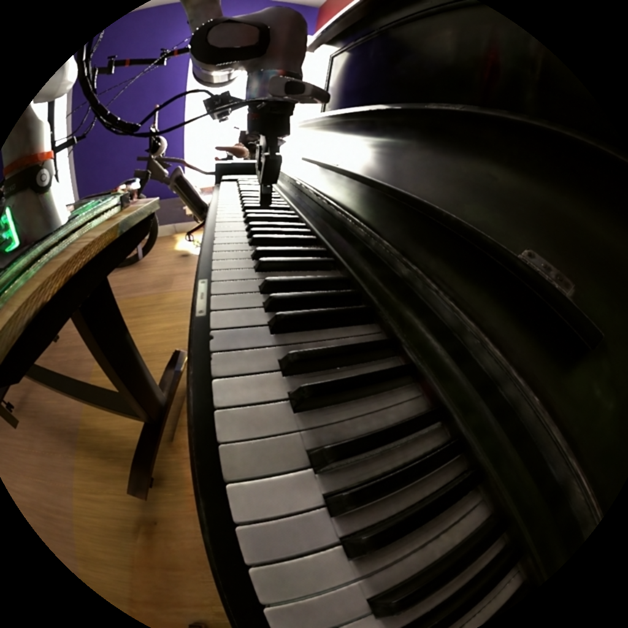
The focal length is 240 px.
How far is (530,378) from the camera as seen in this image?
8.8cm

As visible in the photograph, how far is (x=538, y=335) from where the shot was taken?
93mm

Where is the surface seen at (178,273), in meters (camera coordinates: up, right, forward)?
(0.291, -0.984, 1.564)

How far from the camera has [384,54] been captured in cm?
27.8

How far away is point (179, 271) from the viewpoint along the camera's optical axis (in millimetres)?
1584

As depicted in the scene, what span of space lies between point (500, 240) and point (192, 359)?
0.827 feet

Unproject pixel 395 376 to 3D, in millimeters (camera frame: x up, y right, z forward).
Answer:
(-44, 58, 162)

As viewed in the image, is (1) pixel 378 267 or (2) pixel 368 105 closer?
(1) pixel 378 267

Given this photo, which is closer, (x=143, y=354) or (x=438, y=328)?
(x=438, y=328)

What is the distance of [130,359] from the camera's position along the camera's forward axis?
0.522 meters

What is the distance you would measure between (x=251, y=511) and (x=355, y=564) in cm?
6.0

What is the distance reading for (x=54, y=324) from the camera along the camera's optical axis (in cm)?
24.4

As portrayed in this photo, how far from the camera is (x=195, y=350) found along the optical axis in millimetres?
188

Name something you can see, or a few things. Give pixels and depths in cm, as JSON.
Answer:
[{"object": "white key", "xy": [299, 530], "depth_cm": 8.7}]

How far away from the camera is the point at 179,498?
56.7 cm

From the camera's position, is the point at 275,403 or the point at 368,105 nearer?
the point at 275,403

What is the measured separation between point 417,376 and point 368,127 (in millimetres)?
401

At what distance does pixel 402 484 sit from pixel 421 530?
0.113 ft
